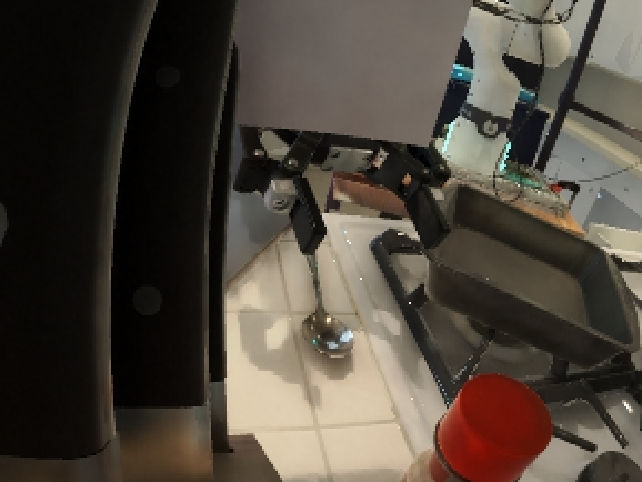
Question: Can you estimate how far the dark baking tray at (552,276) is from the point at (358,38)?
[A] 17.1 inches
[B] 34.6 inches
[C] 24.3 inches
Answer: [A] 17.1 inches

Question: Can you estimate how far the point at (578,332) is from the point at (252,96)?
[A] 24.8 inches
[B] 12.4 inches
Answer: [B] 12.4 inches

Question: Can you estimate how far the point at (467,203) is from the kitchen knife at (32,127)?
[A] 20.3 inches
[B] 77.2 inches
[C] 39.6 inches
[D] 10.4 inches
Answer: [A] 20.3 inches

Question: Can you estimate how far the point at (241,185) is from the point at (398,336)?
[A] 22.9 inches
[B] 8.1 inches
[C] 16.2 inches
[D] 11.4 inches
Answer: [B] 8.1 inches

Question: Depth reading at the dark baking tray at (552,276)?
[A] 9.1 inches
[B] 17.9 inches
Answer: [B] 17.9 inches

